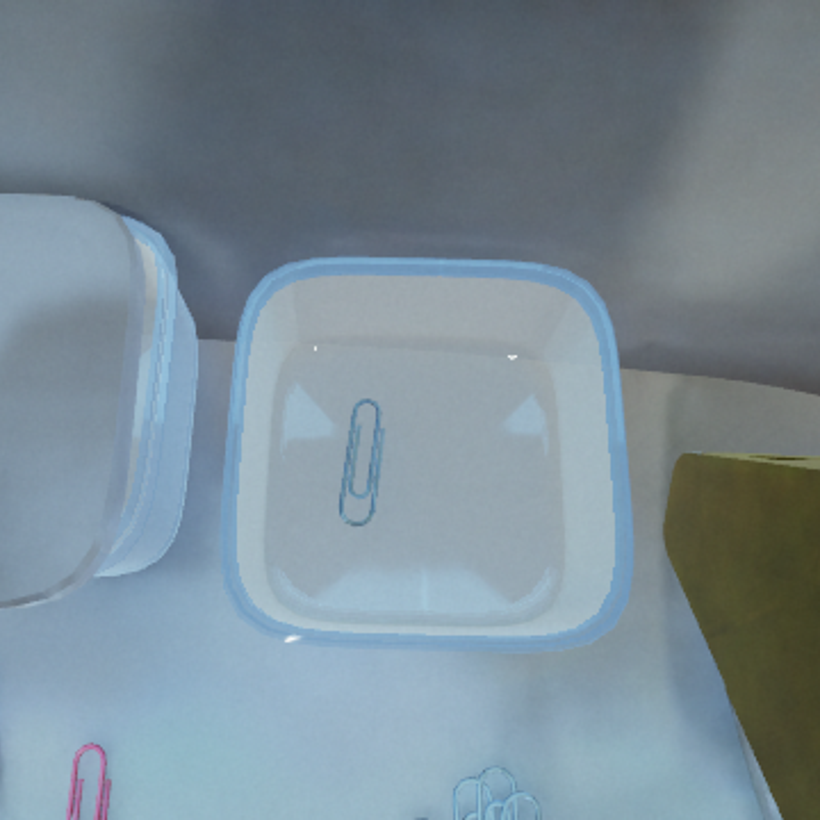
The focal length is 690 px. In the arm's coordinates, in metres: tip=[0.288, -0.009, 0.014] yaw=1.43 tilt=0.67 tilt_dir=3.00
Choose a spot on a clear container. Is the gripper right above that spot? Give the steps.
Clear container: at (495, 411)
Spot straight below the gripper: (338, 543)
Error right in the image ≈ 0.038 m
Error up in the image ≈ 0.032 m
Image right, in the arm's axes = (cos(yaw), sin(yaw)) = (cos(1.43), sin(1.43)) = (0.140, 0.990)
Image up, in the arm's axes = (-sin(yaw), cos(yaw)) = (-0.990, 0.140)
Move = error right × image right + error up × image up = 0.038 × (0.140, 0.990) + 0.032 × (-0.990, 0.140) = (-0.026, 0.042) m
Goal = tip + move = (0.288, -0.009) + (-0.026, 0.042) = (0.262, 0.033) m
Length of the move = √((-0.026)² + 0.042²) = 0.049 m
Lined up (within 0.02 m)? 0.049 ≥ 0.02, so no
